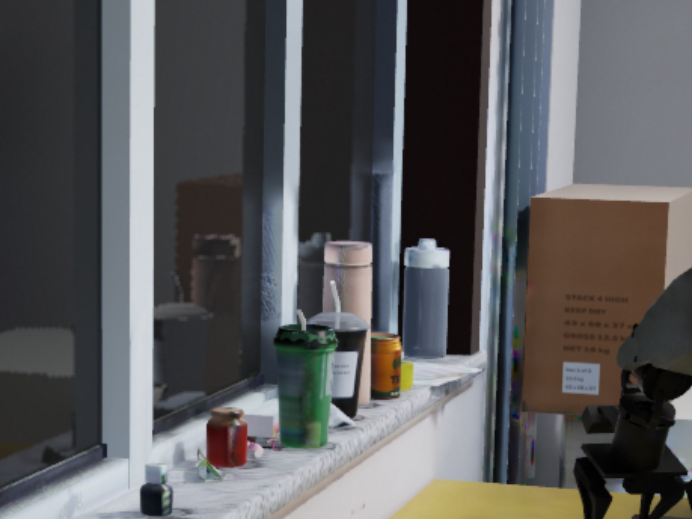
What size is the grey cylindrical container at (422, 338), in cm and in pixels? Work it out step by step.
Real size ≈ 14.5 cm
Edges: (423, 358), (426, 268)
Size in pixels = √((426 - 423)² + (358 - 268)²) = 90 px
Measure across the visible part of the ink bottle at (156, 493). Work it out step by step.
Real size ≈ 5.6 cm
Edges: (156, 461), (156, 515)
Size in pixels = 515 - 461 = 54 px
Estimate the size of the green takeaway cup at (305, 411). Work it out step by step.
Real size ≈ 12.4 cm
Edges: (305, 350), (305, 449)
Size in pixels = 449 - 350 = 99 px
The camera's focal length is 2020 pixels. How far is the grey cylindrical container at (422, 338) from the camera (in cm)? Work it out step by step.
Distance from the camera = focal length · real size / size in pixels = 2020 · 14.5 / 90 = 325.4 cm
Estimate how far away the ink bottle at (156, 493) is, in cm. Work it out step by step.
Distance from the camera = focal length · real size / size in pixels = 2020 · 5.6 / 54 = 209.5 cm
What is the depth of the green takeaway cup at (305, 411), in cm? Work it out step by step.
Distance from the camera = focal length · real size / size in pixels = 2020 · 12.4 / 99 = 253.0 cm
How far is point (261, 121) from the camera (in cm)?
268.3
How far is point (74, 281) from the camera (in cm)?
212.7
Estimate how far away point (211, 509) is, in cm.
214.8
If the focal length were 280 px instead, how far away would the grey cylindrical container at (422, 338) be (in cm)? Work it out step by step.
Distance from the camera = focal length · real size / size in pixels = 280 · 14.5 / 90 = 45.1 cm
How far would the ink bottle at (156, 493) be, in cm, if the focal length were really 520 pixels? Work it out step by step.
Distance from the camera = focal length · real size / size in pixels = 520 · 5.6 / 54 = 53.9 cm
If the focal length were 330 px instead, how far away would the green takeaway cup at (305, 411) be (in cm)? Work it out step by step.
Distance from the camera = focal length · real size / size in pixels = 330 · 12.4 / 99 = 41.3 cm
